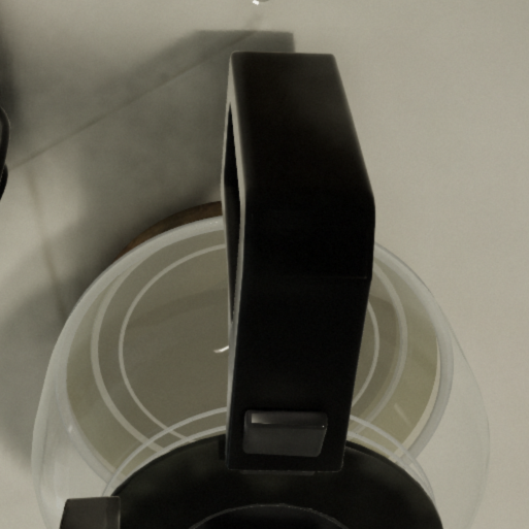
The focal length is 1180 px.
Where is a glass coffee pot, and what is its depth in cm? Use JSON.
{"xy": [337, 431], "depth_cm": 26.8}
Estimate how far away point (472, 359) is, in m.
0.395
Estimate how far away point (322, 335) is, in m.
0.252
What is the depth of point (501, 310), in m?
0.383
